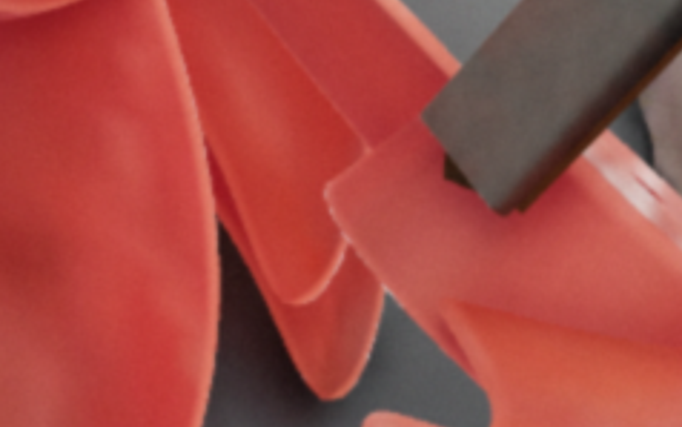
**Question:** Is it more than 2000 millimetres from the camera to the spot at pixel x=167, y=121? Yes or no?
**Answer:** no

**Question:** I'd like the distance from the camera to the spot at pixel x=147, y=176. Say it as you would aloud.
**Answer:** seven hundred seventy-six millimetres

**Question:** I'm trying to figure out if the spot at pixel x=669, y=90 or the spot at pixel x=61, y=179 is closer to the camera. Which?
**Answer:** the spot at pixel x=61, y=179

**Question:** Where along the depth axis is the spot at pixel x=345, y=110, counting from the camera? Say it as you would aloud.
**Answer:** five hundred ninety-nine millimetres

**Question:** In the actual world, the spot at pixel x=345, y=110 is how far from the spot at pixel x=110, y=296? Say it as you would aloud.
**Answer:** one hundred ninety millimetres

**Question:** In this image, which is closer: the spot at pixel x=517, y=394 or the spot at pixel x=110, y=296?
**Answer:** the spot at pixel x=517, y=394

